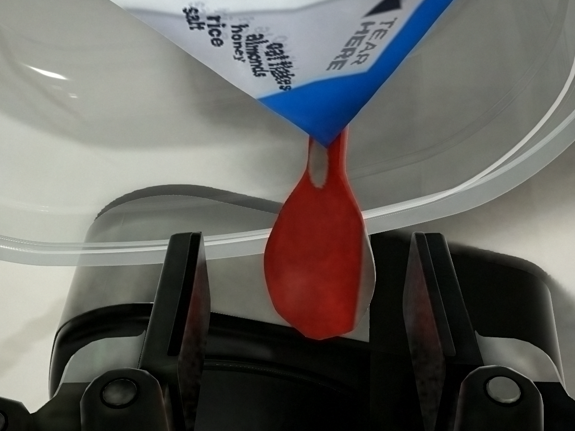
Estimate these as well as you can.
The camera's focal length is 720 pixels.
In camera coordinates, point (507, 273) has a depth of 23.4 centimetres.
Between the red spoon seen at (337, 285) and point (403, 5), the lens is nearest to point (403, 5).
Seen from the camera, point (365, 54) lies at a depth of 11.2 centimetres.
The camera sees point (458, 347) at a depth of 11.4 centimetres.
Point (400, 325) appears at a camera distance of 21.1 centimetres.
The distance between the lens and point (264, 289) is 20.6 centimetres.
